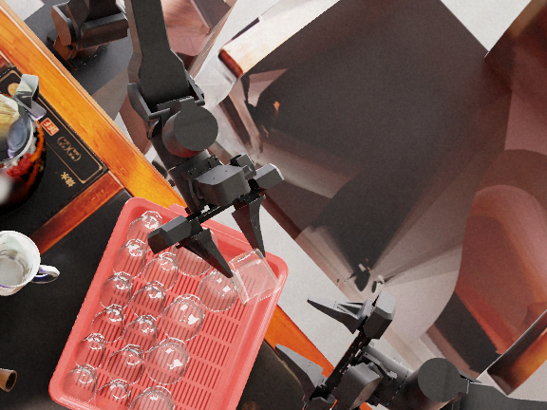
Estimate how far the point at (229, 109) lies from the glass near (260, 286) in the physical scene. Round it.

0.7 meters.

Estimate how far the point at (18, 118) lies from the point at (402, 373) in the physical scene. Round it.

0.6 meters.

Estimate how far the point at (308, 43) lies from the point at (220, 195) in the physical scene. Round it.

0.8 meters.

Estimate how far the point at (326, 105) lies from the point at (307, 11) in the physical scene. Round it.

0.2 meters.

